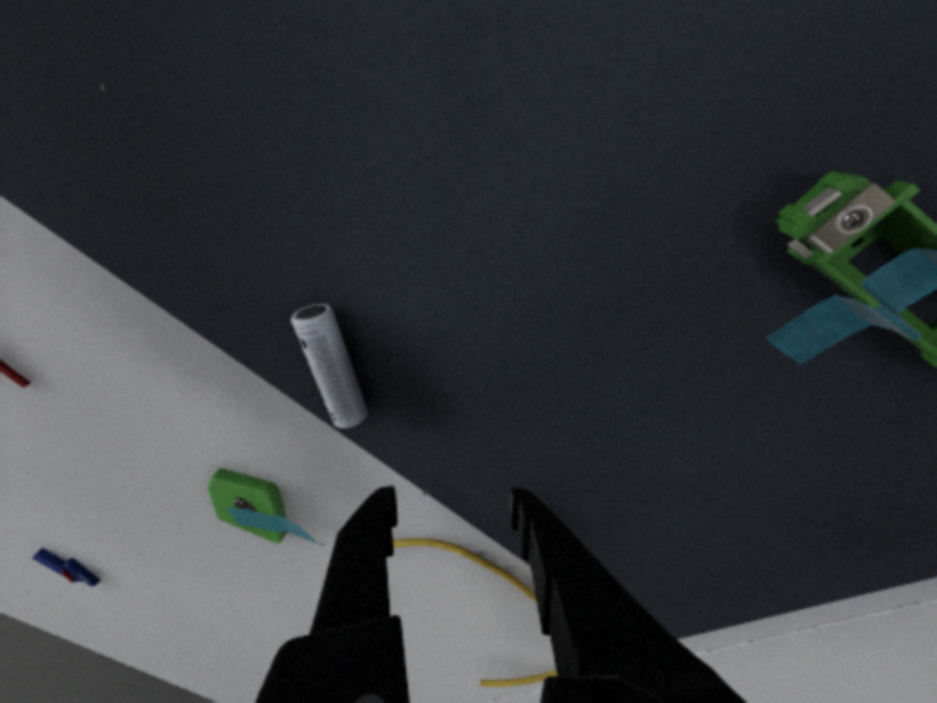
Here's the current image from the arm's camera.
<question>In the wrist camera, up or down from the end effector centerline, how far is the blue connector clip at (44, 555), in centimeters? Answer in JSON. Use signs: + is down.</question>
<answer>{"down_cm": 17.0}</answer>
<question>Which way, and how far, should the hand shift sideways to be centered on the blue connector clip, in centimeters? Answer in JSON. Positive means right.</question>
<answer>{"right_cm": -34.0}</answer>
<question>Along the gripper frame's vertical axis, how far is the green block from where the gripper points, in centimeters? Answer in JSON. Use signs: + is down.</question>
<answer>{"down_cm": 6.9}</answer>
<question>What side-to-side motion aligns the claw with the green block, in centimeters? Answer in JSON. Use signs: + is right.</question>
<answer>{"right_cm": -11.2}</answer>
<question>side-to-side offset of the white battery at (350, 412) from fingertips
Report lengths in centimeters. Answer in JSON. Count right as positive.</question>
<answer>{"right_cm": -4.3}</answer>
